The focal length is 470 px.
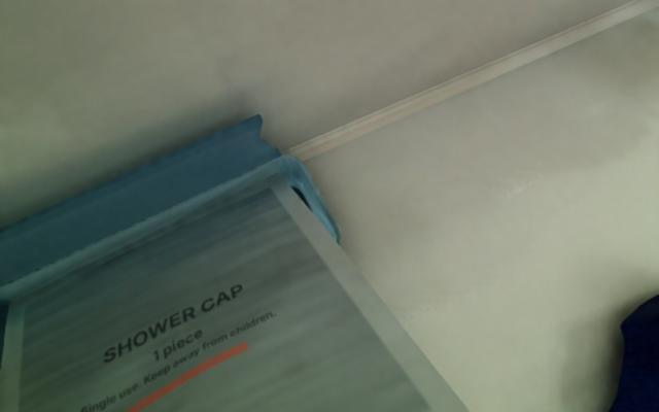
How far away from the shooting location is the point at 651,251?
7.87 inches

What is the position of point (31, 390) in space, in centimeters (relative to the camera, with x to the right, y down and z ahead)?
(-8.5, 5.3, 13.4)

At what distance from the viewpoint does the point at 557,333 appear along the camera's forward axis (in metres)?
0.189

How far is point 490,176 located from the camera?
0.208 metres

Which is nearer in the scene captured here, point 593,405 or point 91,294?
point 91,294

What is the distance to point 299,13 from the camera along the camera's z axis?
125 millimetres

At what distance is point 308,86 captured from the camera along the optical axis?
0.161 m

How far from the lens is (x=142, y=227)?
0.166 meters

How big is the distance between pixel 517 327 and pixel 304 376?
0.366 feet

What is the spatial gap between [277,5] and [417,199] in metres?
0.110

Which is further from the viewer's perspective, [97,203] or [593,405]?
[593,405]

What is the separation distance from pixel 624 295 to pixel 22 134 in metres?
0.220

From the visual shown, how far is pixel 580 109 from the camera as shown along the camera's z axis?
0.219 metres

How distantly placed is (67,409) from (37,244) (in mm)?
49

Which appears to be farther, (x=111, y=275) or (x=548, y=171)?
(x=548, y=171)

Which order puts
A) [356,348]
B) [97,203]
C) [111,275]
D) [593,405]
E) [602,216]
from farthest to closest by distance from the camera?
[602,216] → [593,405] → [111,275] → [97,203] → [356,348]

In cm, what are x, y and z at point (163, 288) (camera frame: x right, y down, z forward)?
(-5.2, 2.6, 14.8)

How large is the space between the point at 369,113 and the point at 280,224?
0.076 metres

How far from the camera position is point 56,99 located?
0.113 metres

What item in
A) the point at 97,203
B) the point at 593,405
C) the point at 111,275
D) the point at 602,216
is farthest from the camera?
the point at 602,216

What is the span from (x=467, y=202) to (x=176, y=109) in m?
0.126

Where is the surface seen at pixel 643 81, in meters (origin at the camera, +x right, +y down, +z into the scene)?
(0.149, -0.059, 0.224)

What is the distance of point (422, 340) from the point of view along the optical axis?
187 millimetres
